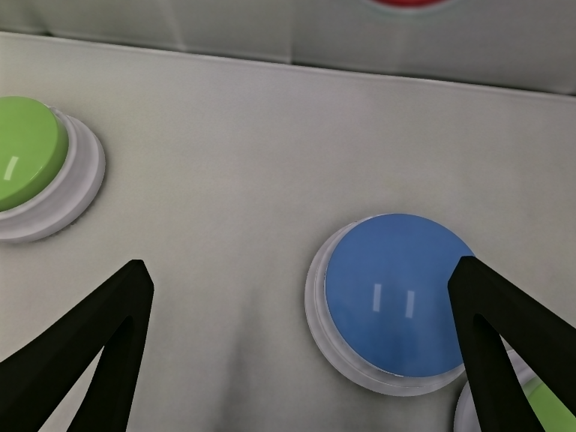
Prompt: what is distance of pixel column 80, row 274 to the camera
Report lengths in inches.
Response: 7.5 in.

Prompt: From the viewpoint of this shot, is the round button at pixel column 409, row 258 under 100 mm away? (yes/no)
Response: No.

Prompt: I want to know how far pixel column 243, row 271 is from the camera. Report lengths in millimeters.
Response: 189 mm.

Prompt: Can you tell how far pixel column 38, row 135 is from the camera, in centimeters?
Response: 18.2 cm.

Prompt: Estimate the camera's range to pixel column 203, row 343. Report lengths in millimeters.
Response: 175 mm.

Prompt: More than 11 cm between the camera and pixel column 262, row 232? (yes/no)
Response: Yes.

